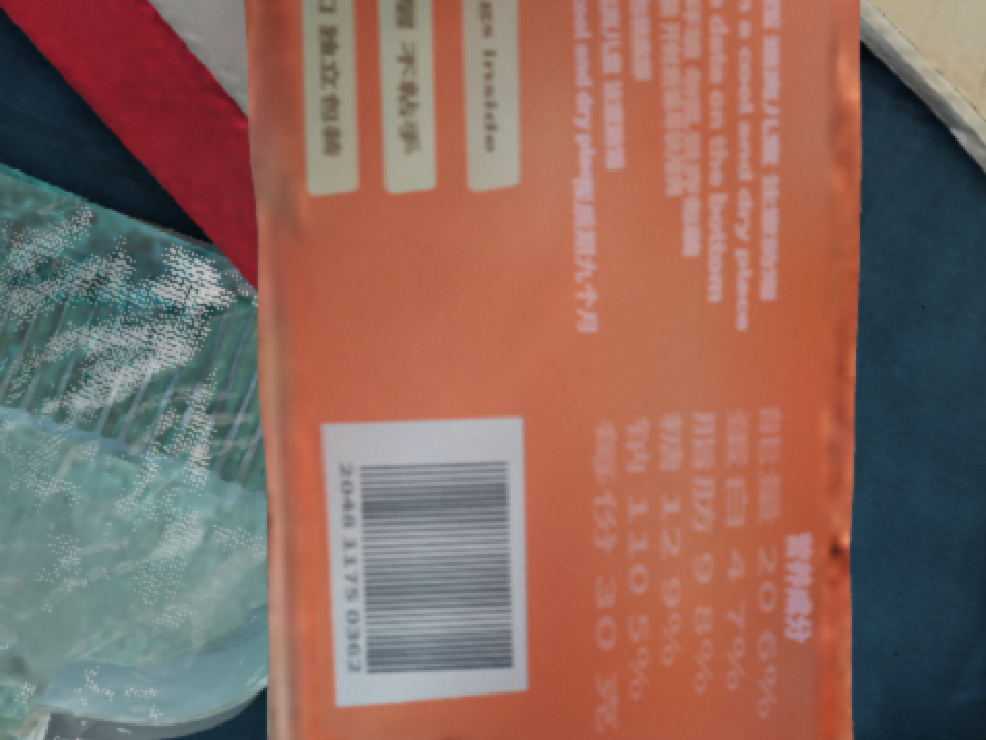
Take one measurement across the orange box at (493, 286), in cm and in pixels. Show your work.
Actual span: about 8.6 cm
Edge pixels: (258, 286), (857, 286)
Apparent span = 857 - 258 = 599 px
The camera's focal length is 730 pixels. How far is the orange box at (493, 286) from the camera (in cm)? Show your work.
Depth = focal length * actual span / apparent span = 730 * 8.6 / 599 = 10.5 cm
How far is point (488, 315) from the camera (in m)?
0.10
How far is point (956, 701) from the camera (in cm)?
25.2
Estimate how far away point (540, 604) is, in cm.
10.9
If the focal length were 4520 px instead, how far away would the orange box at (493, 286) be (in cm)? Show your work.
Depth = focal length * actual span / apparent span = 4520 * 8.6 / 599 = 64.9 cm
